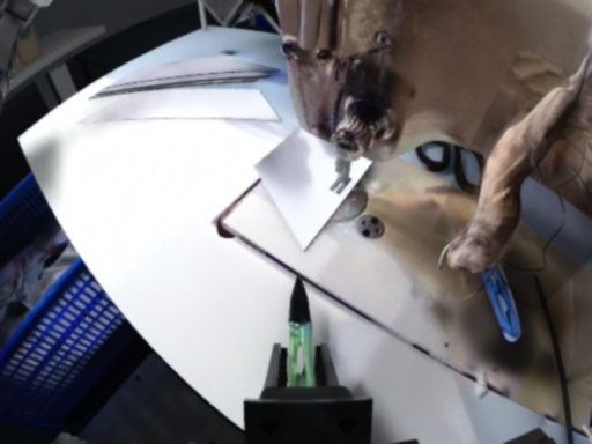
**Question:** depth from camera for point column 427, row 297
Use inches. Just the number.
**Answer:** 8.1

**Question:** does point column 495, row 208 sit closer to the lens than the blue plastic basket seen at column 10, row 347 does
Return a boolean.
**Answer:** true

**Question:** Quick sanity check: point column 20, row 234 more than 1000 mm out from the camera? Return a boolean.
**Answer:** false

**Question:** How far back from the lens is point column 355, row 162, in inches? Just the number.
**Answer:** 11.4

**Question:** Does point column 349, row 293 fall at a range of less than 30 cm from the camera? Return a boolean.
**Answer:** true

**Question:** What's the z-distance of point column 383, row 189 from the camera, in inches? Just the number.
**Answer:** 10.7

